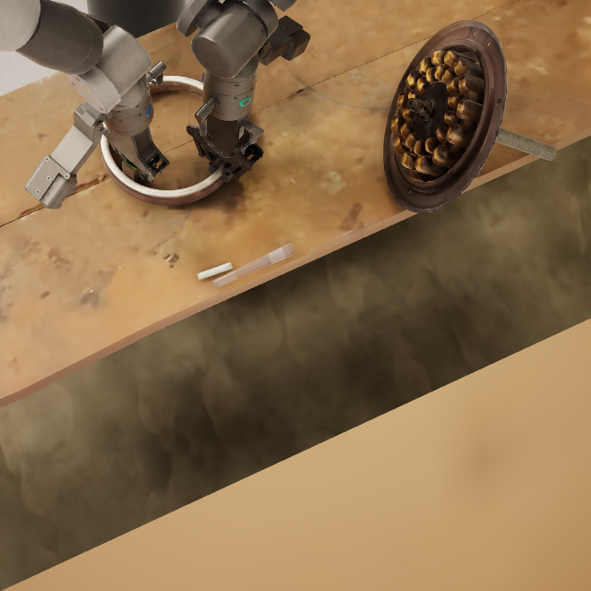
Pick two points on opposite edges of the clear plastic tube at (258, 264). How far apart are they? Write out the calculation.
Actual span ≈ 10.2 cm
Edges: (213, 286), (293, 248)
Apparent span = sqrt((293 - 213)^2 + (286 - 248)^2) = 89 px
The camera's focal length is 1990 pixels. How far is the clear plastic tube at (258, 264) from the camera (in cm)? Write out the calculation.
Distance = focal length * actual span / apparent span = 1990 * 10.2 / 89 = 228.1 cm
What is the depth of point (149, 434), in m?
2.737
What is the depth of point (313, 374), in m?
2.778
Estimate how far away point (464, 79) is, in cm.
219.6
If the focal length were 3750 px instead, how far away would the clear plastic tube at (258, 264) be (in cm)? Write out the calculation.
Distance = focal length * actual span / apparent span = 3750 * 10.2 / 89 = 429.8 cm
